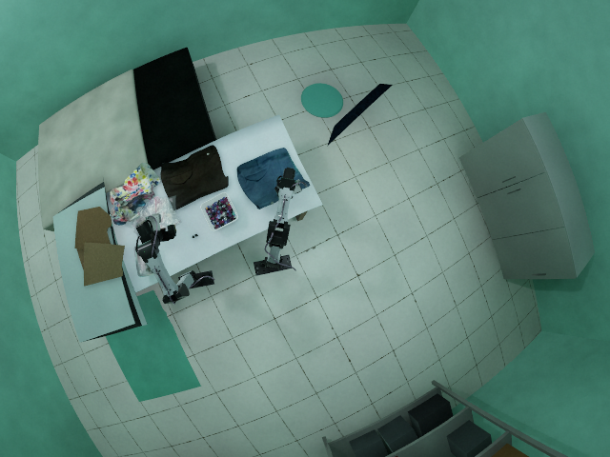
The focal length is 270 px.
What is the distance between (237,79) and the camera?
2047 millimetres

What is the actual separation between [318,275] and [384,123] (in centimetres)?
136.9

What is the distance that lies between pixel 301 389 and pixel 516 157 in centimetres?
230.6

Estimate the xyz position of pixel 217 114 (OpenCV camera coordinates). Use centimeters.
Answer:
(-69.4, -90.6, 198.2)

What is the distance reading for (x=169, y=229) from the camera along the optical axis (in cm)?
115.9

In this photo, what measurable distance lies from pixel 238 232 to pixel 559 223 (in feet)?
7.056

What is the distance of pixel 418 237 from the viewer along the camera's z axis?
2.027 m

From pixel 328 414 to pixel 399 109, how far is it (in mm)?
2592

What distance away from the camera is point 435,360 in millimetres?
1905

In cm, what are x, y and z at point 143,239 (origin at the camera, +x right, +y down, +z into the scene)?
(-66.9, 4.5, 100.2)

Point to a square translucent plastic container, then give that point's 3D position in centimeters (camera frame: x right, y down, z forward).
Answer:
(222, 195), at (-47.6, -19.0, 153.0)

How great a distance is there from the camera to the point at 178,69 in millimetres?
1686

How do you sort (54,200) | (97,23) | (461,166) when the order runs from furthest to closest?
(461,166)
(54,200)
(97,23)

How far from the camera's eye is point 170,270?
1.481 m

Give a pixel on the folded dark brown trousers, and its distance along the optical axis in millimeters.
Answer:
(190, 180), 1546 millimeters

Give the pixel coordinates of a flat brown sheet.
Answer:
[109,263]

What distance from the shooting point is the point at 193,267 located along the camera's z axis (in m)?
1.805

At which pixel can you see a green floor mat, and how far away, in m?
(136,357), 1.648 m

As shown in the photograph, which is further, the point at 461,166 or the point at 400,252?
the point at 461,166

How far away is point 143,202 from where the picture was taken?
1.500 m

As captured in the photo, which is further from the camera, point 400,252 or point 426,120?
point 426,120
